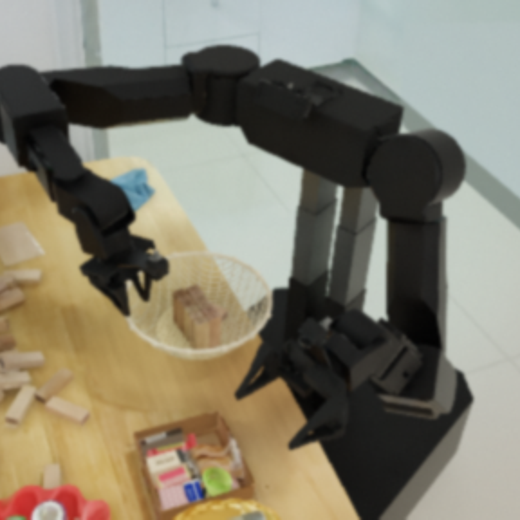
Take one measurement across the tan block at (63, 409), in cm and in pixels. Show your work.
Actual size ≈ 7.0 cm
Endpoints: (47, 402), (88, 419)
Size in pixels = √((88 - 47)² + (419 - 402)²) = 44 px
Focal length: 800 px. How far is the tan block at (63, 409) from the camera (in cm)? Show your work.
Distance = focal length · actual size / size in pixels = 800 · 7.0 / 44 = 127.3 cm
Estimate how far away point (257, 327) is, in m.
1.261
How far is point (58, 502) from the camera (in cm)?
103.8
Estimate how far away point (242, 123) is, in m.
1.384
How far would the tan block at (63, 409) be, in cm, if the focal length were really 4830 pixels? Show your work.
Distance = focal length · actual size / size in pixels = 4830 · 7.0 / 44 = 768.4 cm
